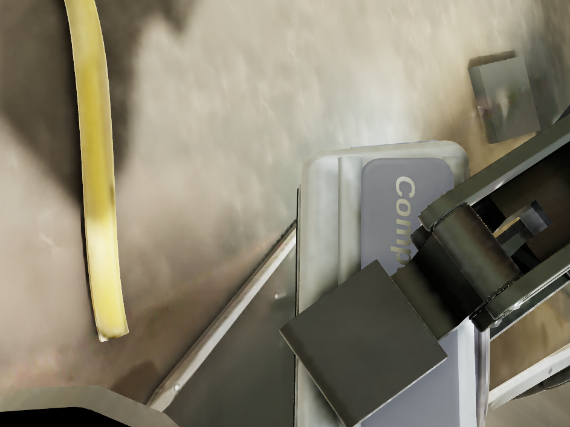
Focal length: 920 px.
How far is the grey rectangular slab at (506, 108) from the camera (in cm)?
59.0
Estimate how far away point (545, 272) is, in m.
0.124
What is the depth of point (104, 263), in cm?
30.2
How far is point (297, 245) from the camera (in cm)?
15.1
